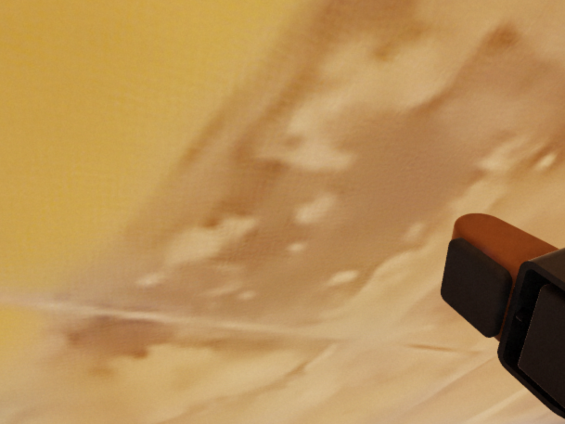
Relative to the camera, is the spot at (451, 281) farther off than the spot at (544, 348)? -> yes
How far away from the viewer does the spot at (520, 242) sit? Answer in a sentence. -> The spot at (520, 242) sits about 14.2 cm away.
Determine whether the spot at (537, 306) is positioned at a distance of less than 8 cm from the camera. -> no
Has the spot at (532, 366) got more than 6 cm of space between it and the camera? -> yes
